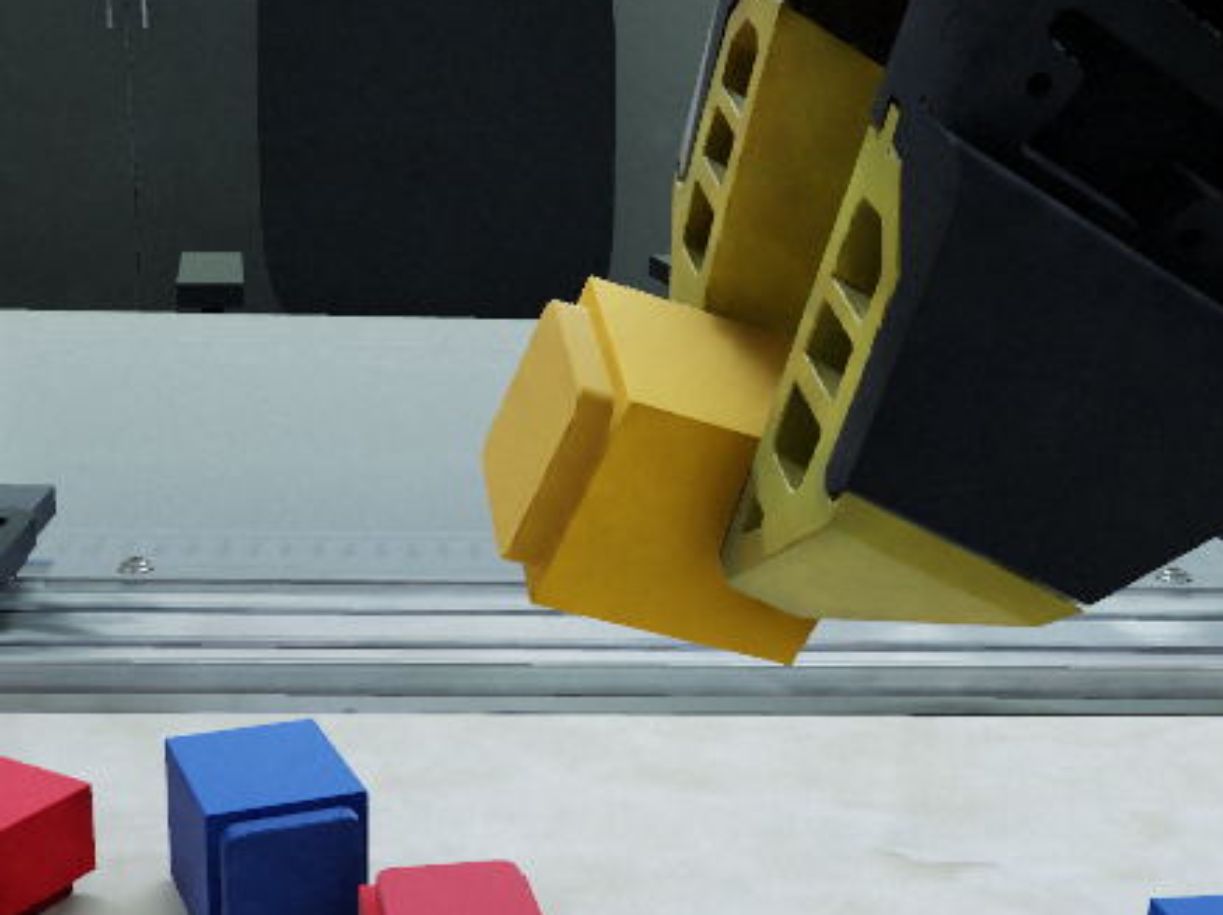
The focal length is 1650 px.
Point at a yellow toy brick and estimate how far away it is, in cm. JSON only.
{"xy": [667, 454], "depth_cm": 19.8}
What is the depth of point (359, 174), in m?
2.100
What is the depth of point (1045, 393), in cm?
16.6
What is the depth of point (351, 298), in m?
2.121
